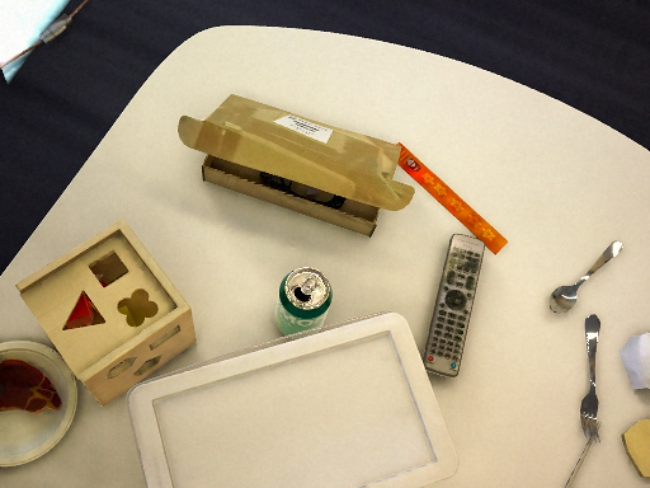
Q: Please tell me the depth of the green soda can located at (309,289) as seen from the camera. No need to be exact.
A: About 0.91 m
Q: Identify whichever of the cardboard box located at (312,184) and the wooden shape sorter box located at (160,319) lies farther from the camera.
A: The cardboard box
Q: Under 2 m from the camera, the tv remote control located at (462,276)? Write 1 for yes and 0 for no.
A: 1
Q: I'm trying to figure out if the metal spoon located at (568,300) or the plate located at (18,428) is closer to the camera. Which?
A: The plate
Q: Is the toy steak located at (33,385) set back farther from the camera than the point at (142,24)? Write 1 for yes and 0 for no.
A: 0
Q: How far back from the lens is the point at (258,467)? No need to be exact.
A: About 0.83 m
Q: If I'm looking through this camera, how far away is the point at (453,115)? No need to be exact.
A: About 1.18 m
